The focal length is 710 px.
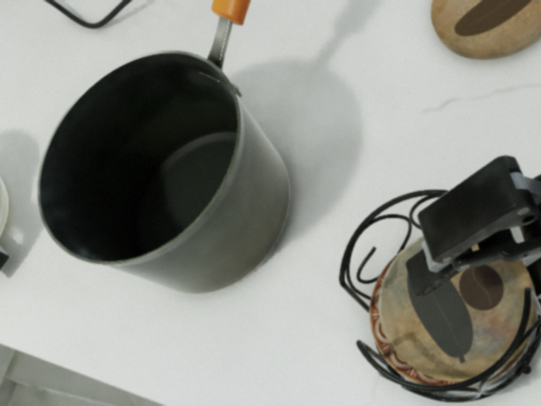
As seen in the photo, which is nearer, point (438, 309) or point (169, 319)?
point (438, 309)

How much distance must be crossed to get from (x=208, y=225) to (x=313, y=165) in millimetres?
132

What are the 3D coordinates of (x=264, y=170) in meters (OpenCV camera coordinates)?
(-0.004, -0.024, 0.523)

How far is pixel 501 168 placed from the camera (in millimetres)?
323

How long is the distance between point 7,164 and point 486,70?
48.2 cm

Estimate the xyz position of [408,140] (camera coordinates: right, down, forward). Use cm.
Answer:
(10.6, -4.8, 54.9)

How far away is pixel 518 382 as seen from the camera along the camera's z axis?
0.447m

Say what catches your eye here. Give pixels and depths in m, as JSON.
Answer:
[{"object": "dark saucepan", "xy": [164, 133], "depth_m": 0.620}, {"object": "wire coaster basket", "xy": [535, 302], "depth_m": 0.413}]

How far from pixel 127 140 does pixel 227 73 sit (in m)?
0.117

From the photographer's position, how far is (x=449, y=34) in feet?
1.830

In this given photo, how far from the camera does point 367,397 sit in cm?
48.5

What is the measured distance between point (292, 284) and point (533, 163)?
197 millimetres

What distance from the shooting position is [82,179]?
1.903 ft

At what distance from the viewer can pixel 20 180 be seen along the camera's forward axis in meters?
0.723

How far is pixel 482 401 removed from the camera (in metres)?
0.452

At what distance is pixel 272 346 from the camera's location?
0.531 meters

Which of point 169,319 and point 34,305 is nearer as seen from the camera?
point 169,319

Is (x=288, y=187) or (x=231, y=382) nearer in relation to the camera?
(x=231, y=382)
